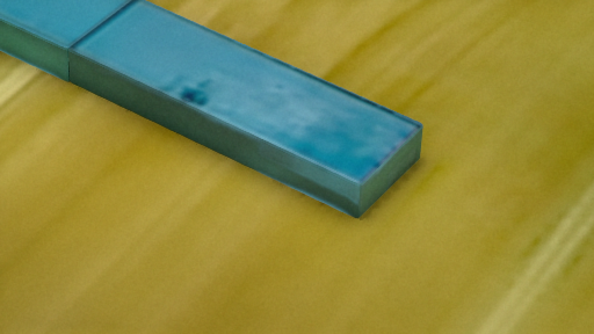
> What's the depth to point (118,75)?
around 50.1 centimeters
> At what distance from the camera does the long light blue block at pixel (153,65) appear?
around 50.2 centimeters
> Depth of point (194,63) from the viewer?
around 50.3 centimeters
